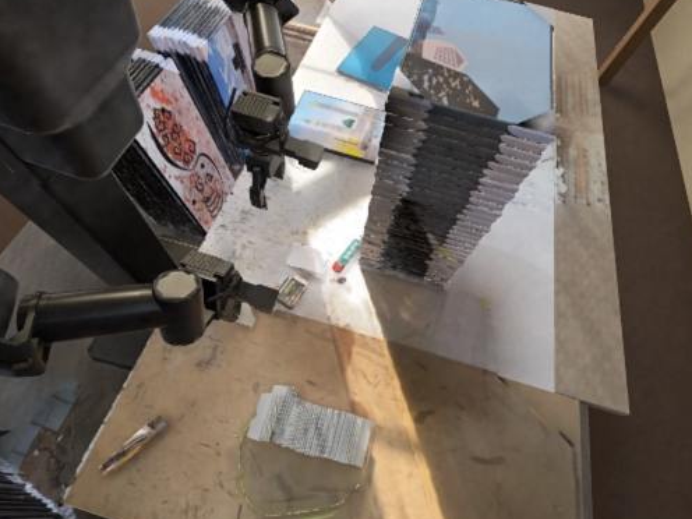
Is the camera more than 110 centimeters away from the point at <592, 445>?
yep
Is the camera more than 270 centimeters away from the point at <108, 268>?
nope
Is the camera more than 240 centimeters away from the point at <667, 515>?
nope
Is the camera more than 66 centimeters away from the point at <36, 59>?
nope
Is the camera more than 62 centimeters away from the point at <366, 126>?
yep
Is the camera more than 30 centimeters away from the point at <76, 39>?
yep
Could you estimate how far the point at <9, 34> is from the camera (centimetres)?
37.5
